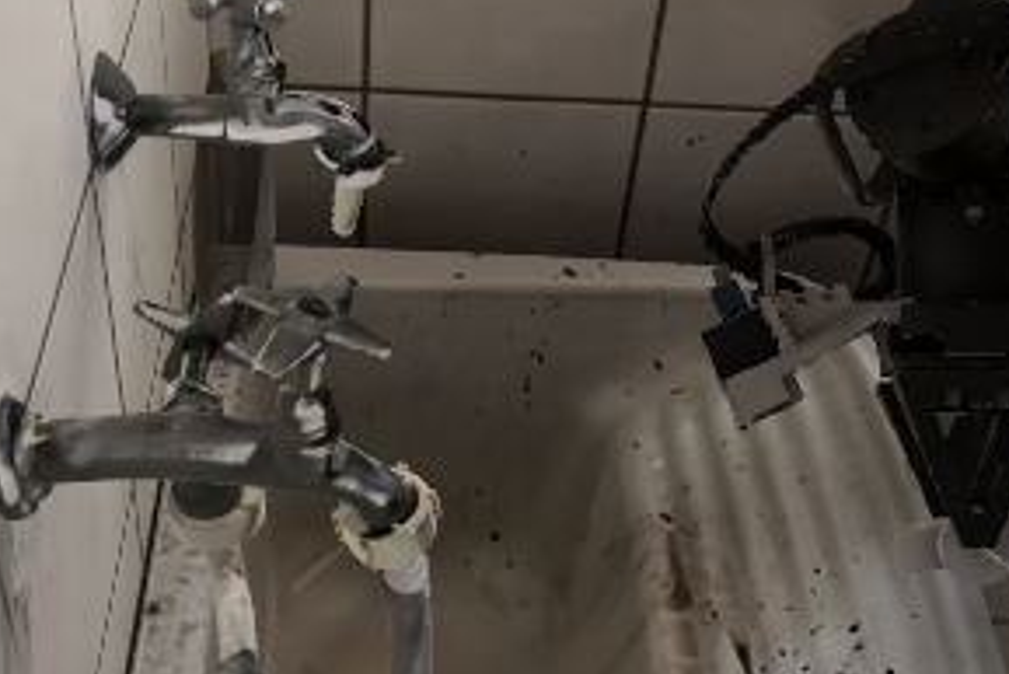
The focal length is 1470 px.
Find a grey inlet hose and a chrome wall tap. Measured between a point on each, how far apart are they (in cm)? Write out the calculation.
Grey inlet hose: pixel (413, 633), depth ≈ 55.3 cm
Chrome wall tap: pixel (302, 116), depth ≈ 64.2 cm
Offset in the image plane ≈ 21.5 cm
Depth offset = 64.2 - 55.3 = 8.9 cm
Straight-line distance = √(offset in the image plane² + depth offset²) = √(21.5² + 8.9²) = 23.3 cm
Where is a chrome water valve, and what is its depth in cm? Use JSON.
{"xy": [288, 452], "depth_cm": 48.3}
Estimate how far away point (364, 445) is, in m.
1.104
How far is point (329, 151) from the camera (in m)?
0.655
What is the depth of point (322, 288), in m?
0.468
